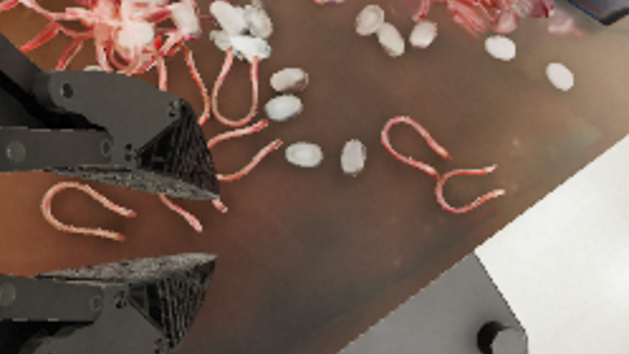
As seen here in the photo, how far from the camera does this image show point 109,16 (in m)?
0.242

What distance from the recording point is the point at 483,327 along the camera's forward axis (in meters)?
0.645

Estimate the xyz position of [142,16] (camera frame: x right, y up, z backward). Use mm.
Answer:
(-77, 74, -250)

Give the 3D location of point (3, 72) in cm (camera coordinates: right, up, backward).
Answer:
(-5.8, 1.9, -10.6)

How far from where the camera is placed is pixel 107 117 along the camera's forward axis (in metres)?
0.127

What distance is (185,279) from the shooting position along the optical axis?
0.167 meters

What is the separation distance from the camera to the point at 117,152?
0.131m

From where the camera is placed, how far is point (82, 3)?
0.252 metres

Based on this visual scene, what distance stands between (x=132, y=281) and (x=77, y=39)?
15.3 centimetres

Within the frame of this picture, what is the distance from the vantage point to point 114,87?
13.0 cm

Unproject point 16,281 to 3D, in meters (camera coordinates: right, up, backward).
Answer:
(-0.055, -0.021, -0.102)

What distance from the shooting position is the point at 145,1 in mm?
245

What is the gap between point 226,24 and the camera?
0.252 metres
